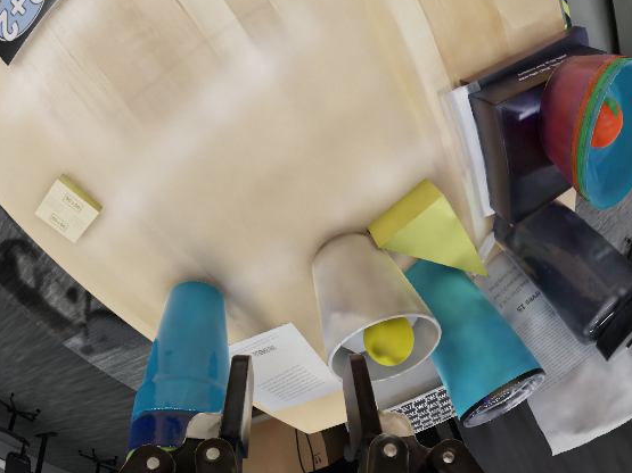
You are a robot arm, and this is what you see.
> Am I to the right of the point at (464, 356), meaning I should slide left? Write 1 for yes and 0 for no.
0
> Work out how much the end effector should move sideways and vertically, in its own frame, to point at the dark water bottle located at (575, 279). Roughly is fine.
right 0.25m, down 0.03m
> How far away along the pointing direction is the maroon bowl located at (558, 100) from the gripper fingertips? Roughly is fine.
0.11m
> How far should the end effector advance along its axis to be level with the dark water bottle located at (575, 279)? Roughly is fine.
0.08m
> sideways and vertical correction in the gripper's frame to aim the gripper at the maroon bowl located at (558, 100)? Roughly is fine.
right 0.19m, up 0.11m
